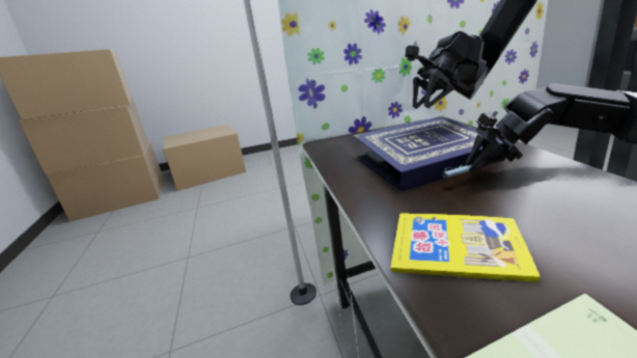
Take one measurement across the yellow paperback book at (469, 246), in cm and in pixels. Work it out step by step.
Real span ≈ 20.5 cm
Edge pixels: (395, 241), (529, 250)
Apparent span = √((529 - 395)² + (250 - 241)²) = 134 px
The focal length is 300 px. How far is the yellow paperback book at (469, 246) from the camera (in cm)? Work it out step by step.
Depth = focal length × real span / apparent span = 300 × 20.5 / 134 = 45.9 cm
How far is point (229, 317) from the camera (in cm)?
129.6
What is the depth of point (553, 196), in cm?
62.1
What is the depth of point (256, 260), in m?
1.618
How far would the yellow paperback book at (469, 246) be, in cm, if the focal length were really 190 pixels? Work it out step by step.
Depth = focal length × real span / apparent span = 190 × 20.5 / 134 = 29.1 cm
